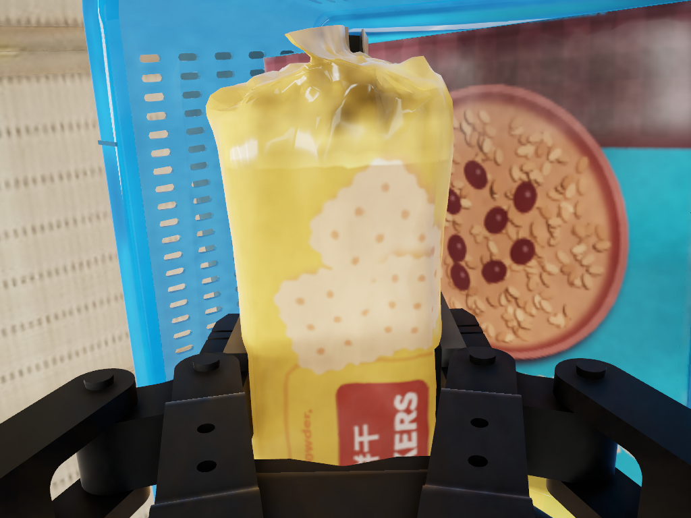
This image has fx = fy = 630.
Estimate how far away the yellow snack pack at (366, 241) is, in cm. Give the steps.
True size ~ 4.0 cm
Edge pixels: (234, 258), (443, 232)
Apparent size = sqrt((443 - 234)**2 + (258 - 232)**2) = 211 px
Depth = focal length * true size / apparent size = 630 * 4.0 / 211 = 11.9 cm
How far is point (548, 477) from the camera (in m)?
0.11
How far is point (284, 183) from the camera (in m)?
0.11
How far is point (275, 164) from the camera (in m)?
0.11
